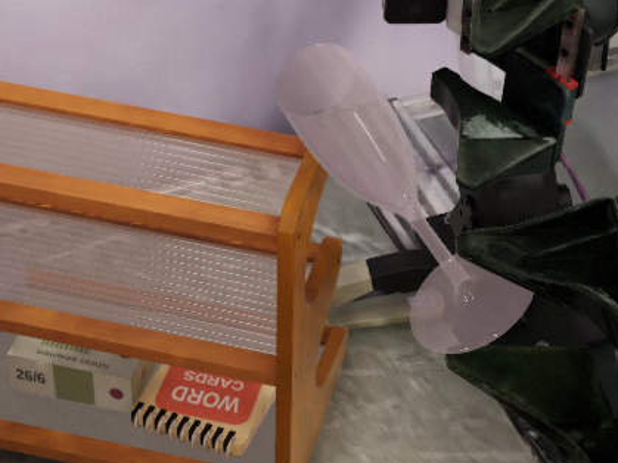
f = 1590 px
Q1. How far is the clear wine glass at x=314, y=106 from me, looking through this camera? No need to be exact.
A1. approximately 89cm

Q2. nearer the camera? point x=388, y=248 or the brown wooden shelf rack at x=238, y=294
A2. the brown wooden shelf rack at x=238, y=294

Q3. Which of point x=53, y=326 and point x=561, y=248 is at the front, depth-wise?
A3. point x=561, y=248

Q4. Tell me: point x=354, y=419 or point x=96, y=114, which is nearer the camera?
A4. point x=96, y=114

